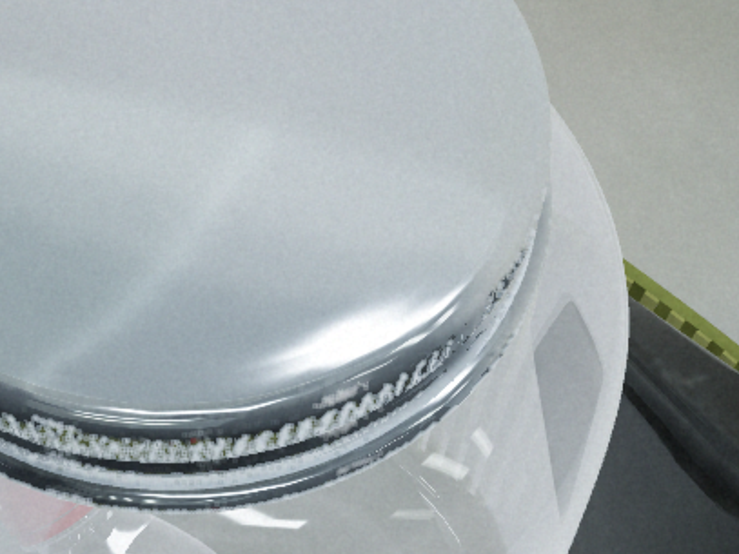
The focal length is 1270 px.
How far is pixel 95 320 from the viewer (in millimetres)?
79

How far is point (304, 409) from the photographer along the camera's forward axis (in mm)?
79

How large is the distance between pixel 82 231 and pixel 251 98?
1.6 centimetres

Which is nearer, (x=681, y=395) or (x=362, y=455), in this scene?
(x=362, y=455)

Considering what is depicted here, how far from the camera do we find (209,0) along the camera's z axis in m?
0.094

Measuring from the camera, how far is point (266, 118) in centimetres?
8.8

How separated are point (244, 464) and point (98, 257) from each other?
1.6 centimetres

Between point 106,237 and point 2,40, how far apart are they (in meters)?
0.019

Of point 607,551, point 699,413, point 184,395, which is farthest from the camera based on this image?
point 607,551

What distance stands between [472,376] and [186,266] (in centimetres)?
2.2

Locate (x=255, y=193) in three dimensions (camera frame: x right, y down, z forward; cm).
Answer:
(-0.8, -0.6, 8.5)

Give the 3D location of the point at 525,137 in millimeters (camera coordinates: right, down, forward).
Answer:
(11, -10, 89)

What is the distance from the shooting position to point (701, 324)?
0.223 metres

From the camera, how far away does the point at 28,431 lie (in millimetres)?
80

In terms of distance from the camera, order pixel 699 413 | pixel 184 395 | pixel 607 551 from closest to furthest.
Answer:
pixel 184 395, pixel 699 413, pixel 607 551

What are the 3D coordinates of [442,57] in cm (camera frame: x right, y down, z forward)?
(0.5, -1.6, 9.1)

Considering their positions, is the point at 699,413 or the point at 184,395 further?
the point at 699,413

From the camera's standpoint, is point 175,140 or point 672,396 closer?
point 175,140

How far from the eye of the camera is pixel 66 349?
0.078 meters

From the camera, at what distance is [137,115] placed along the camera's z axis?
88 mm

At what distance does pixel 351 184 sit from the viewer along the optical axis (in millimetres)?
85
